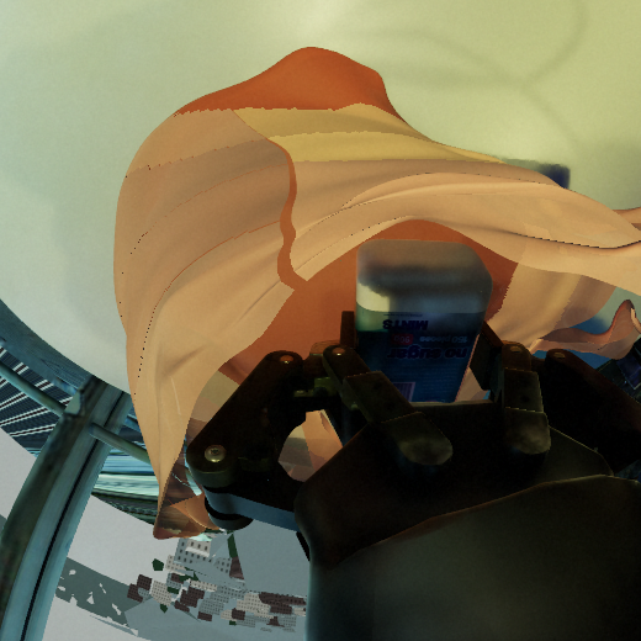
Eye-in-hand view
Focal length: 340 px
what depth is the point at (x=125, y=78) at
Use a full sentence. Answer: The point at (x=125, y=78) sits 14.2 cm from the camera.
what depth is the point at (x=126, y=167) at
Use a full sentence. Answer: The point at (x=126, y=167) sits 17.7 cm from the camera.
what depth is the point at (x=506, y=5) at
Use a full sentence. Answer: The point at (x=506, y=5) sits 10.1 cm from the camera.
what depth is the point at (x=436, y=295) at
Use a full sentence. Answer: The point at (x=436, y=295) sits 12.3 cm from the camera.
what depth is the point at (x=572, y=450) at
Use a full sentence. Answer: The point at (x=572, y=450) sits 6.9 cm from the camera.
what depth is the point at (x=382, y=472) at
Use a full sentence. Answer: The point at (x=382, y=472) sits 7.3 cm from the camera.
